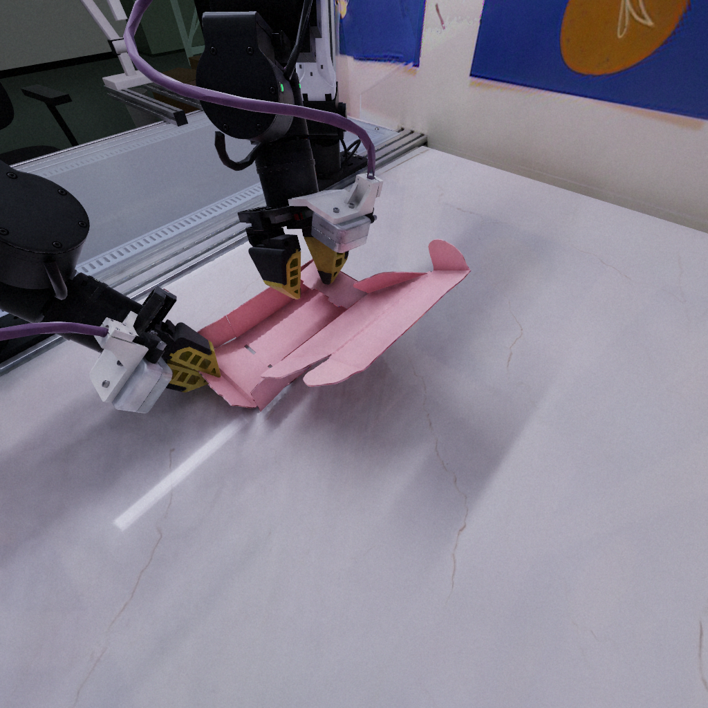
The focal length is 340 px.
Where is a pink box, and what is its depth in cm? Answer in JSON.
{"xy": [252, 383], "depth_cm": 37.5}
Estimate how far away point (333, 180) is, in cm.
67.4
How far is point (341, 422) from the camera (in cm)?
35.2
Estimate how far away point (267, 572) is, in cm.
27.1
